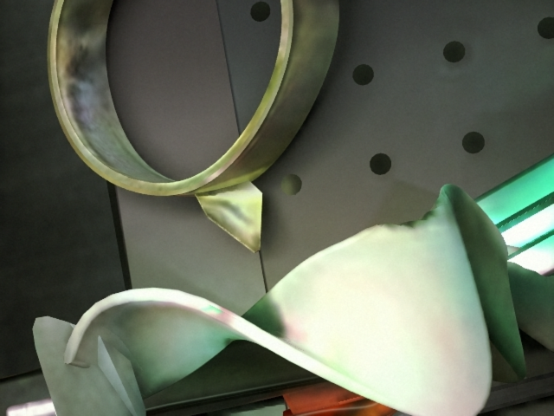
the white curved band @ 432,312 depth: 185 mm
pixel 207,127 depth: 339 mm
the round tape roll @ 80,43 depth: 339 mm
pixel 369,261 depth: 181 mm
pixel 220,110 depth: 338 mm
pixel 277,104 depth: 291 mm
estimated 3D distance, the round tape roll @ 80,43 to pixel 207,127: 45 mm
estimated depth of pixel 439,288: 184 mm
